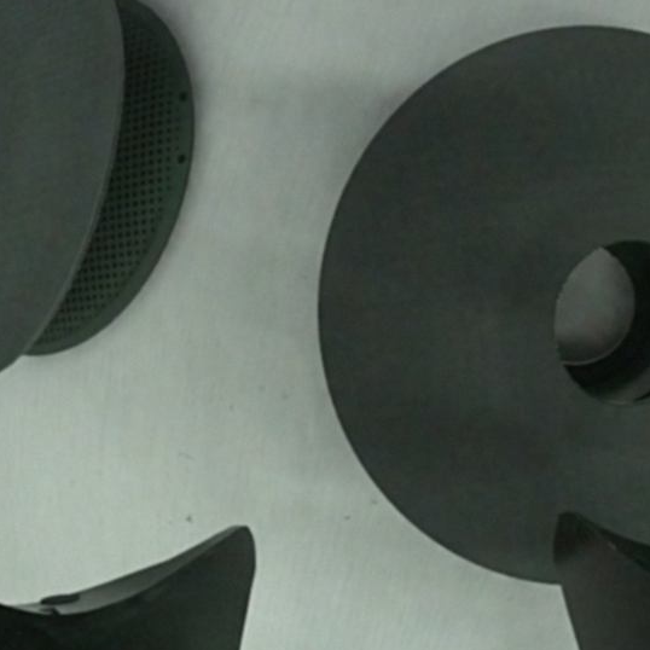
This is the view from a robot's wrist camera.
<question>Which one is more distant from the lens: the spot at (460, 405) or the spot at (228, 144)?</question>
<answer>the spot at (228, 144)</answer>
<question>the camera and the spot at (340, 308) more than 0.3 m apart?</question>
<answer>no</answer>
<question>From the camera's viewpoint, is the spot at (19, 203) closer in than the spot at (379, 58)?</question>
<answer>yes</answer>
